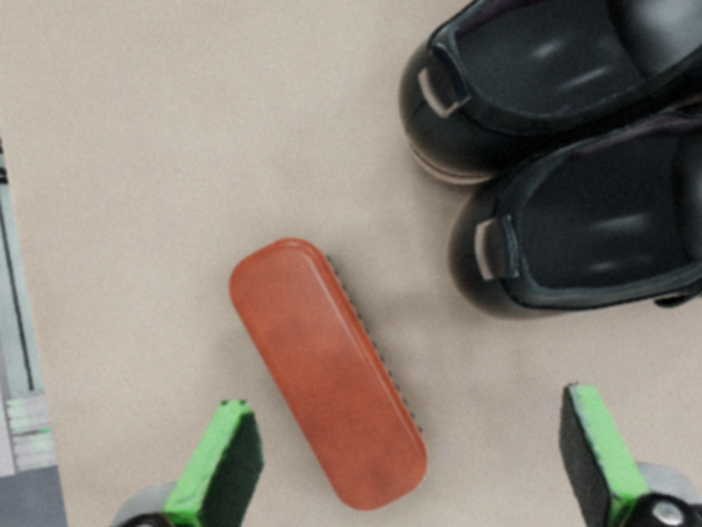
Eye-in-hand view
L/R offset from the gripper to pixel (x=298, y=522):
7 centimeters left.
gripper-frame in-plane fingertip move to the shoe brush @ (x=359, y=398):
3 centimeters left, 6 centimeters down.
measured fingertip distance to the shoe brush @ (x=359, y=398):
10 centimeters.
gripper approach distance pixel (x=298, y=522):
8 centimeters.
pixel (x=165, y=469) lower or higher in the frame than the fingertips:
Lower.
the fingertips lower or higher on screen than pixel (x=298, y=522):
Higher.
